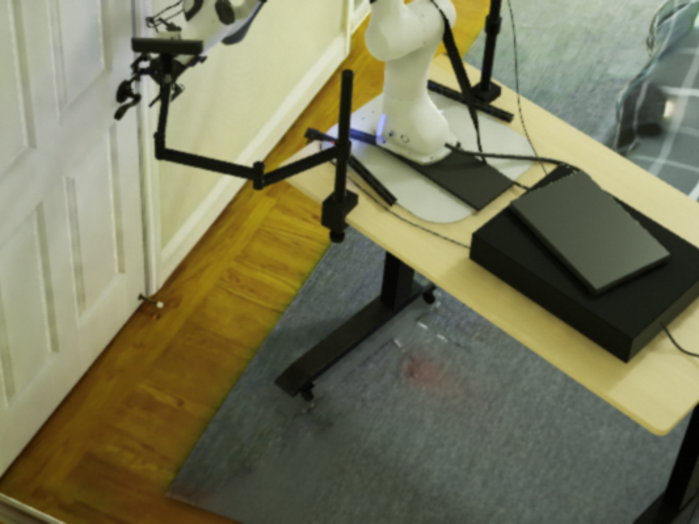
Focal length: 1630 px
Input: At what distance from the camera does pixel column 158, row 425 appear in metres? A rough figure will do.
Output: Approximately 4.7 meters.
Input: What is the distance between the camera and the black rectangular slab at column 565, row 223 in metres? A rough figure will do.
Output: Approximately 3.9 meters.
Input: nearer the camera? pixel column 24, row 452 or pixel column 653, row 317
Output: Pixel column 653, row 317.
Input: Tell me how far into the scene pixel column 116, row 405 sits, measured from the camera. Use metres. A rough figure will do.
Output: Approximately 4.8 meters.
Input: distance from camera to pixel column 501, row 258 in metres? A rough figure will do.
Output: Approximately 3.9 meters.
Input: Pixel column 253, row 311 — depth in metres? A rough figure will do.
Output: Approximately 5.0 meters.
Input: Could you tell me how far apart pixel column 158, row 425 and pixel column 241, row 360 really are in metres? A rough figure will do.
Output: Approximately 0.3 meters.
Input: Compute the depth of pixel column 241, row 360 in camera coordinates. Use metres. A rough figure will do.
Output: Approximately 4.9 meters.
